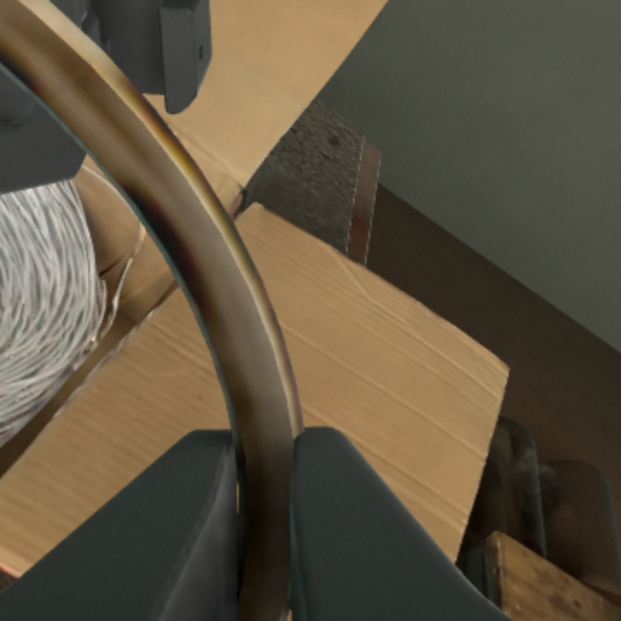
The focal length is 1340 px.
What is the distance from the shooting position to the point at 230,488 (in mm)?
83

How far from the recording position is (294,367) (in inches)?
20.66

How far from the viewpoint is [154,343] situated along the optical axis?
49.8 cm

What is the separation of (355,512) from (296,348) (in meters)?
0.470

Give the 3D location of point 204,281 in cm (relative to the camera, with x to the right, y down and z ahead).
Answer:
(-0.6, -0.2, 7.7)

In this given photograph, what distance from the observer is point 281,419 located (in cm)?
8.3

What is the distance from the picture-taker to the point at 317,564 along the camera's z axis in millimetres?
58

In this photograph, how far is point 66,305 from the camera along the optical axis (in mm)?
564

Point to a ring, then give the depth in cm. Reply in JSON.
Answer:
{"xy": [56, 61], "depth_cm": 7.0}

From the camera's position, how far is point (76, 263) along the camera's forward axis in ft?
1.949

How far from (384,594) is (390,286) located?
57.0cm

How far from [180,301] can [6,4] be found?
456mm

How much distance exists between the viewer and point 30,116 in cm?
19.8

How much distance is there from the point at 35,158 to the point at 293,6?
50.6cm

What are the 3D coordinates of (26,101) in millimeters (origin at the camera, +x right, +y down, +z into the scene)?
(-41, -30, 198)
